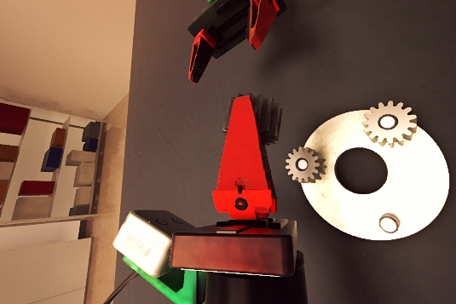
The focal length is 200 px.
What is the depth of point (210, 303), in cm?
9.9
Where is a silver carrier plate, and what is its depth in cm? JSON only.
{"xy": [414, 182], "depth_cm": 18.7}
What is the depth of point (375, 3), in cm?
25.1
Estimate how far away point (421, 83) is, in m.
0.20
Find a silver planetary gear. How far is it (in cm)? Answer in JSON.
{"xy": [410, 124], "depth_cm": 17.7}
